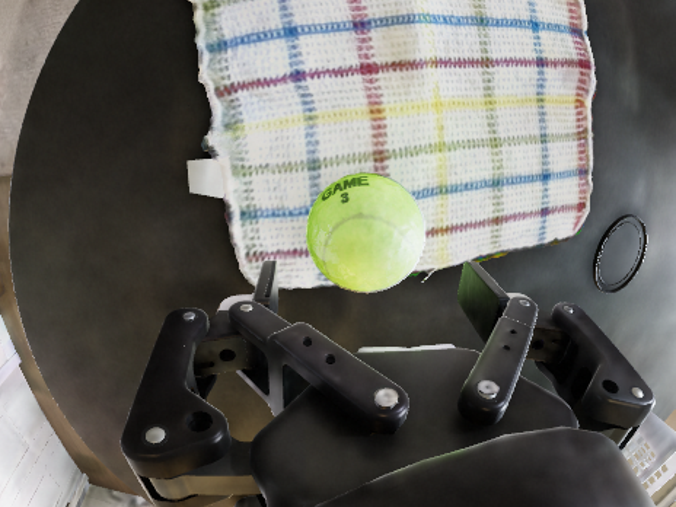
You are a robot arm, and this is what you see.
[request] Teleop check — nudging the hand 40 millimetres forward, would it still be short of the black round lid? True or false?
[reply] true
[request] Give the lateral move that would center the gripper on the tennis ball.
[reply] left 4 millimetres
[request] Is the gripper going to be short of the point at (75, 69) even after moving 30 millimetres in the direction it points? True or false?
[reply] true
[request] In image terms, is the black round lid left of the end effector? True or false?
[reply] false
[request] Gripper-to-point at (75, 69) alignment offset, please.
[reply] left 193 millimetres, up 118 millimetres
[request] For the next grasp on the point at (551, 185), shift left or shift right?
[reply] right
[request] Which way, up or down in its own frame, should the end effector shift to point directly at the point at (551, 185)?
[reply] up
